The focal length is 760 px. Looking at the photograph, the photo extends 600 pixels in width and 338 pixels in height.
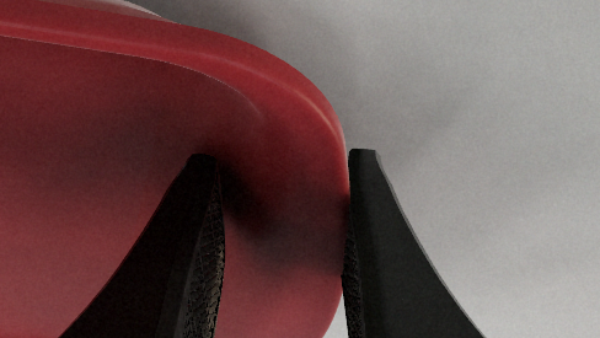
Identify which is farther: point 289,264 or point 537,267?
point 537,267

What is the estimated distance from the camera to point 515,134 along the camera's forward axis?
156 mm

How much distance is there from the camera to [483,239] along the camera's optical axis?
21.1 centimetres

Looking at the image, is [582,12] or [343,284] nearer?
[582,12]

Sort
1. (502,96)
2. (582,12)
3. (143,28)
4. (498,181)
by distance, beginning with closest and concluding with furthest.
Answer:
(143,28), (582,12), (502,96), (498,181)

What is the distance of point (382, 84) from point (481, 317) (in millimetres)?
176

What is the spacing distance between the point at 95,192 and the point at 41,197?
0.01 m

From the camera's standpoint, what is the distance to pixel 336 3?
117mm

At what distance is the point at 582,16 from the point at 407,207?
8.1cm

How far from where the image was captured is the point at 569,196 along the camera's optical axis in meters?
0.18

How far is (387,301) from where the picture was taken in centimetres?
10.7

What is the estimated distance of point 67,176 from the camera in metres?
0.16

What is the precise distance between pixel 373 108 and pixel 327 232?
2.8 centimetres

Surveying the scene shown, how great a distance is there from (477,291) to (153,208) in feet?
0.43

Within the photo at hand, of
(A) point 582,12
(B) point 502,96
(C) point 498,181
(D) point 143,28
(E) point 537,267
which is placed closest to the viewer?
(D) point 143,28

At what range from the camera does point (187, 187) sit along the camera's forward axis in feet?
0.43

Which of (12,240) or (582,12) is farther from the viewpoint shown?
(12,240)

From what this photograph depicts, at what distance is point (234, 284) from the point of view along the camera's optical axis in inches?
6.89

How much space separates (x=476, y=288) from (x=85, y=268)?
0.417 ft

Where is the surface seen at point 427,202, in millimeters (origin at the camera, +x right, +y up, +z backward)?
(32, -8, -188)

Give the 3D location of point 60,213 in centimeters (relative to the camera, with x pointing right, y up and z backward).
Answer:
(-5.6, -1.0, -17.8)

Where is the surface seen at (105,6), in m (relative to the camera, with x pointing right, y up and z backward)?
(-0.026, 0.021, -0.100)

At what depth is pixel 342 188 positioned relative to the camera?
0.12m
